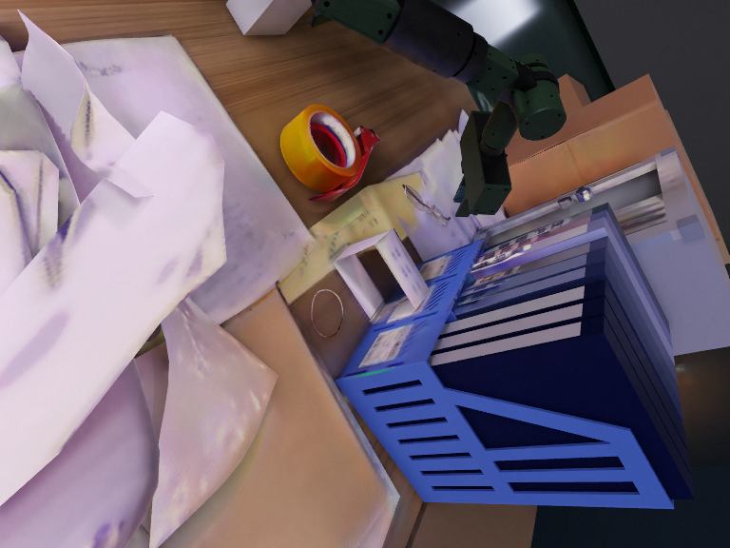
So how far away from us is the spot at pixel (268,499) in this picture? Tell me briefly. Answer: Looks like 43.8 cm.
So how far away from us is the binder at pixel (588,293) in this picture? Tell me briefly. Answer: Looks like 42.4 cm.
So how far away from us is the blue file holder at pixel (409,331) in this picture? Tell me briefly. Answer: Looks like 54.7 cm.
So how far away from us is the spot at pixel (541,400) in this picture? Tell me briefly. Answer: Looks like 43.0 cm.
